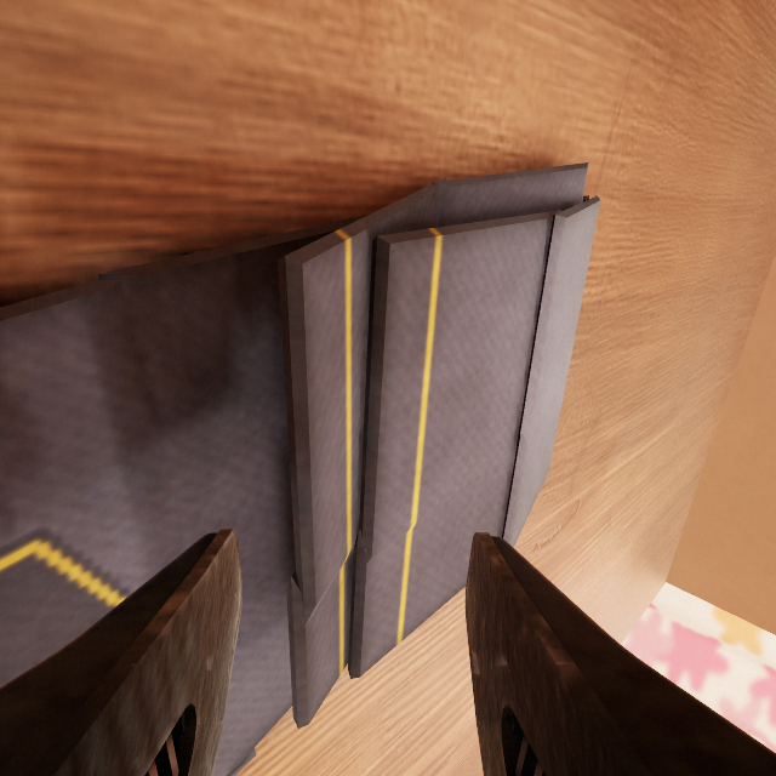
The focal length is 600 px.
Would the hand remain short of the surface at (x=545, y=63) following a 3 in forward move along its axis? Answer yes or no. yes
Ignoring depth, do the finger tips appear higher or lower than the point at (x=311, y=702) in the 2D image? In the 2D image, the finger tips appear higher than the point at (x=311, y=702).
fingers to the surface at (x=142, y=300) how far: Approximately 2.2 in.
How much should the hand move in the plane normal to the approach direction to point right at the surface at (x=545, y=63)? It's 2.2 in right and 2.8 in up in the gripper's frame.
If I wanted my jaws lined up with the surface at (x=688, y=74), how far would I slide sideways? 5.7 in right.
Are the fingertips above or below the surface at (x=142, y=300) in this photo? In the photo, the fingertips are below the surface at (x=142, y=300).
